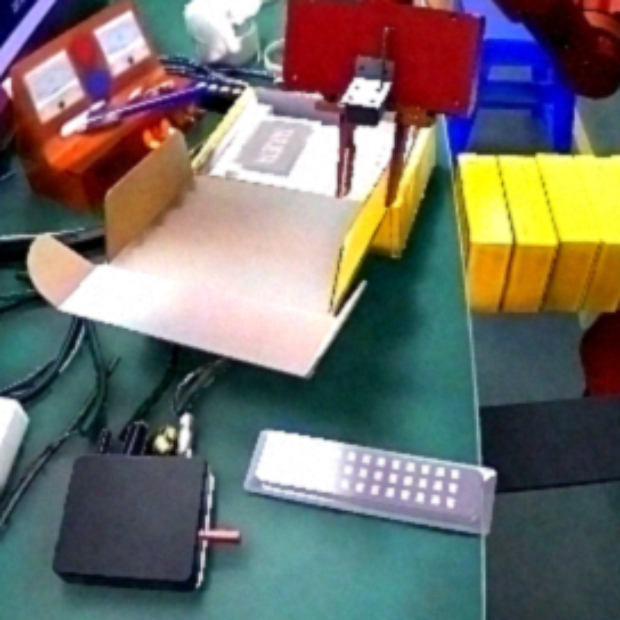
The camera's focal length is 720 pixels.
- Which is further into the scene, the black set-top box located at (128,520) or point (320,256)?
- Point (320,256)
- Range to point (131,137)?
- 772 mm
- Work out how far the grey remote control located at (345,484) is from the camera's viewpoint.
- 524 mm
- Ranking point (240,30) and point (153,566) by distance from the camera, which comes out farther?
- Point (240,30)
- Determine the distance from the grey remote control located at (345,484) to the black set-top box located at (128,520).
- 162 mm
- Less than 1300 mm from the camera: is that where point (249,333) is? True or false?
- True
